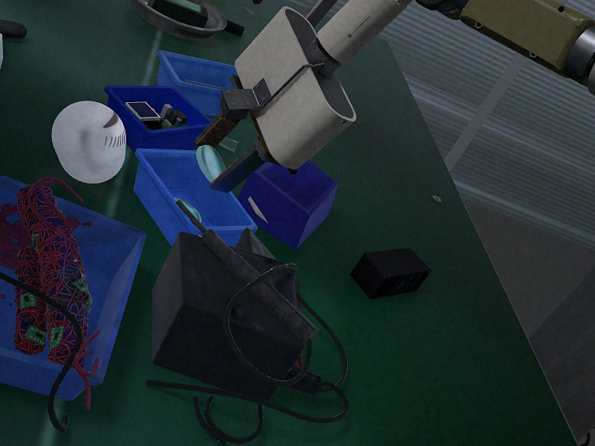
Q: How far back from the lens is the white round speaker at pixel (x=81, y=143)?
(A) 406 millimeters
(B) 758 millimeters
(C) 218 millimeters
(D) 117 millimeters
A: B
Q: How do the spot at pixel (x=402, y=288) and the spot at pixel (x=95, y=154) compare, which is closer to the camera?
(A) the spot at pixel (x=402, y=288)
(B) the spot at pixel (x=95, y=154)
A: B
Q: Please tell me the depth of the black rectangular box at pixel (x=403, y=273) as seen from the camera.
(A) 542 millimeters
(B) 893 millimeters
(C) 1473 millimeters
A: B
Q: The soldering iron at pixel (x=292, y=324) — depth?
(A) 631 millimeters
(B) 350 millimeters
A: A
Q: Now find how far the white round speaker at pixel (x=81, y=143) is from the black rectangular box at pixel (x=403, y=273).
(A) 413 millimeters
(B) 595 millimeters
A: A
